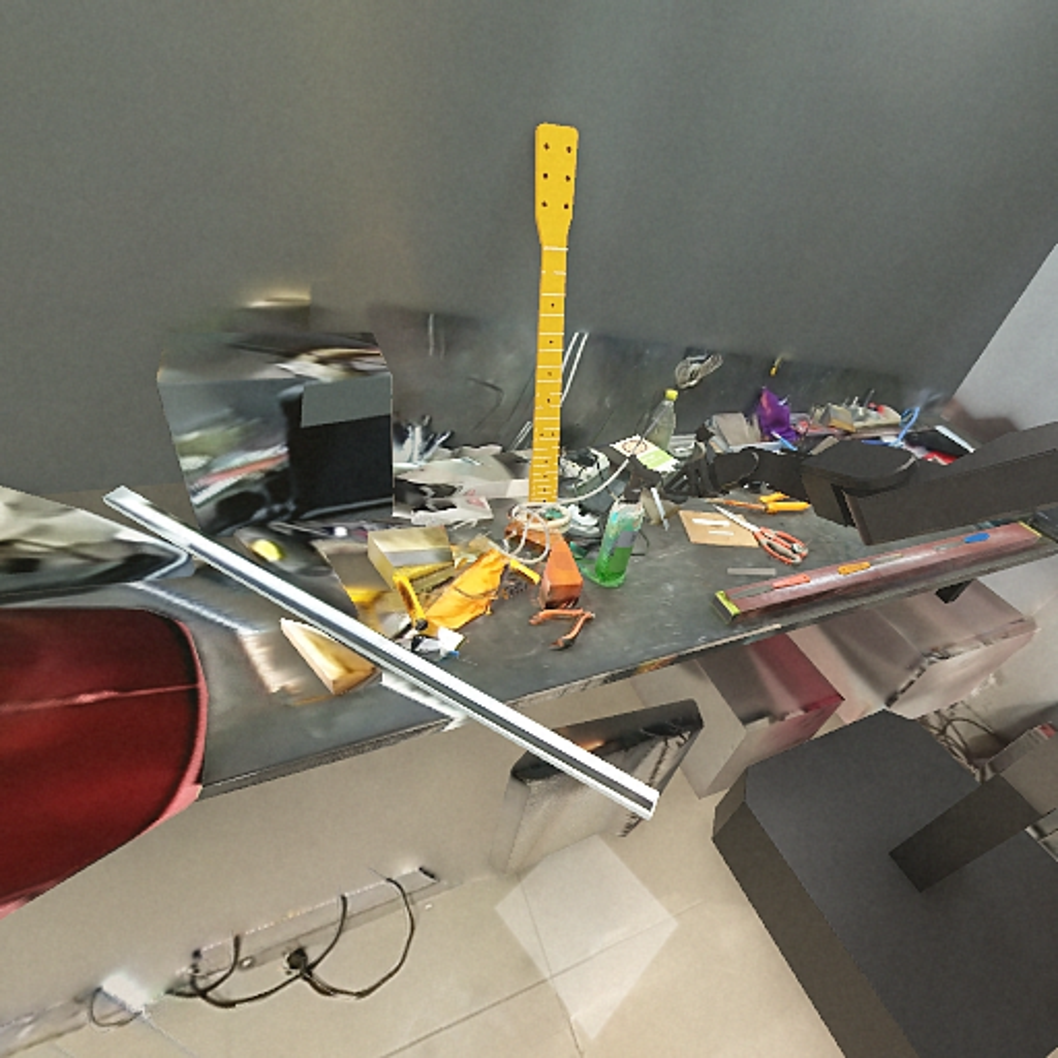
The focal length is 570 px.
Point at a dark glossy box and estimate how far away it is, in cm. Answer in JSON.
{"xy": [284, 391], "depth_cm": 83.4}
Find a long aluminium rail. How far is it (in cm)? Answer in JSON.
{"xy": [426, 676], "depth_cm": 78.6}
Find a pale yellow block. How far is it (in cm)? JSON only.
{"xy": [391, 552], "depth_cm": 90.5}
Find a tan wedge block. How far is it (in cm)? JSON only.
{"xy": [313, 645], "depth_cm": 78.9}
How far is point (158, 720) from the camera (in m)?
0.694
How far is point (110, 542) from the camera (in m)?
0.854
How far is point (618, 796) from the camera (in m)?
0.724
